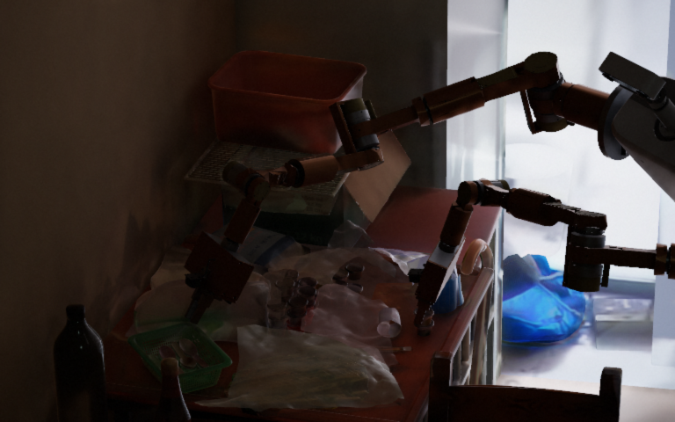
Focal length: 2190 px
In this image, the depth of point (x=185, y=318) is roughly 4.4 m.
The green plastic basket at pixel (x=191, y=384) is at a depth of 4.3 m.
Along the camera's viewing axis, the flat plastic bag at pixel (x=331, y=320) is 4.4 m out.
